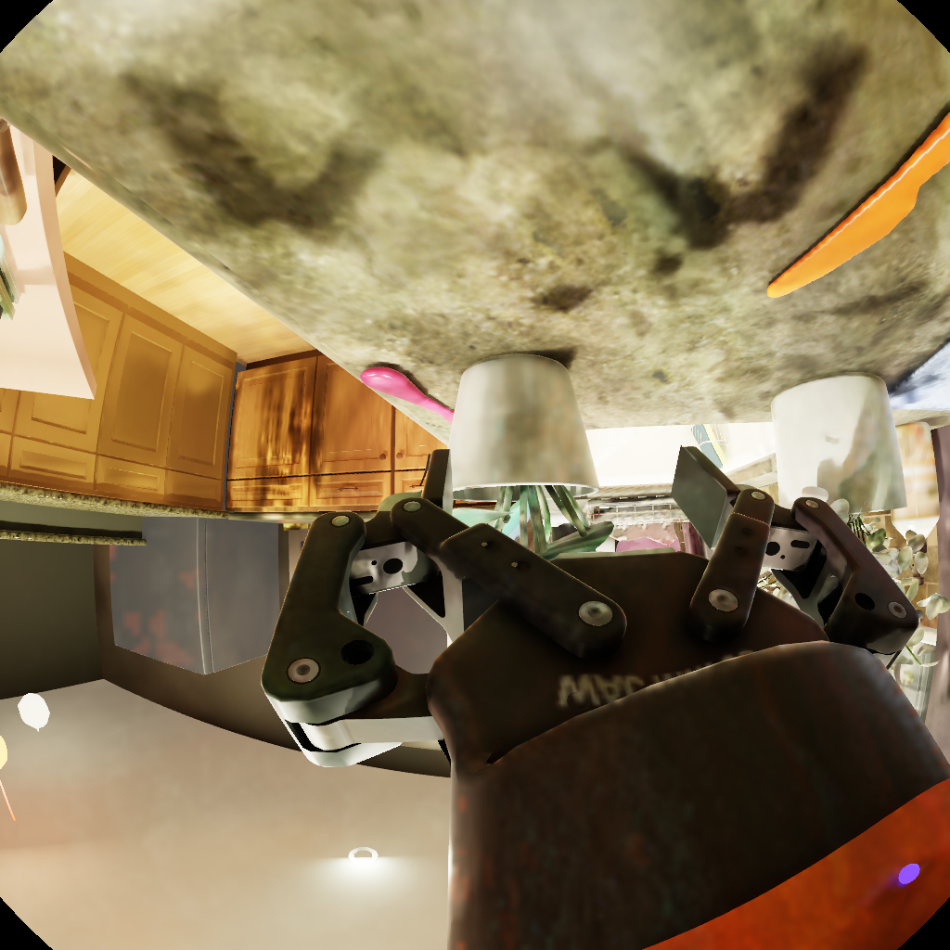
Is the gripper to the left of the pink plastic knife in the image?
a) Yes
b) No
b) No
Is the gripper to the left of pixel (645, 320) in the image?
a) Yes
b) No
a) Yes
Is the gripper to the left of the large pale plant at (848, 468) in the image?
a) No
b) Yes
b) Yes
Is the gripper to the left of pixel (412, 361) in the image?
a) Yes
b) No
b) No
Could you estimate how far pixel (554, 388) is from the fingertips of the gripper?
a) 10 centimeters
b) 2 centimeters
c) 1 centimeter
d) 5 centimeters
d) 5 centimeters
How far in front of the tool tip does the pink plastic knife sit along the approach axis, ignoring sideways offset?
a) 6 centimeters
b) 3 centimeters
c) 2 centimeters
a) 6 centimeters
